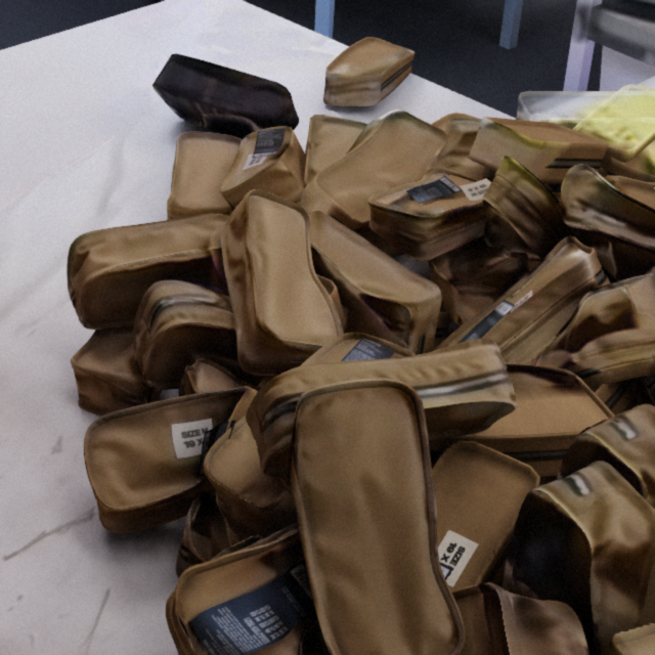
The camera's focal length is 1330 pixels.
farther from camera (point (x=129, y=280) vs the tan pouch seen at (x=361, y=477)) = point (x=129, y=280)
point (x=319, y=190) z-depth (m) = 1.41
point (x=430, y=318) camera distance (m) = 1.24
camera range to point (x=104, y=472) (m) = 1.09
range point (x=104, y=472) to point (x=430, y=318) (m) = 0.34
